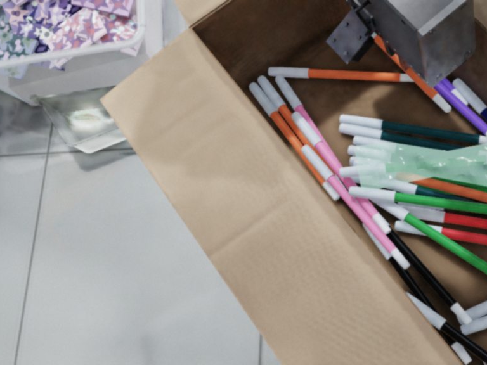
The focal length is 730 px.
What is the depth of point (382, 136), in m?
0.659
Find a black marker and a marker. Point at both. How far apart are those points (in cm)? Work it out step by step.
Black marker: pixel (434, 283), depth ≈ 60.0 cm
Marker: pixel (454, 135), depth ≈ 64.8 cm
Difference across the image ≈ 12.8 cm
Depth difference = 64.8 − 60.0 = 4.8 cm
Total distance = √(difference across the image² + depth difference²) = √(12.8² + 4.8²) = 13.7 cm
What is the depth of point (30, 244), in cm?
124.7
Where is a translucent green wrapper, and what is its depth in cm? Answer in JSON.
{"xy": [375, 163], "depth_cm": 62.5}
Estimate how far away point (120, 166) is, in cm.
126.7
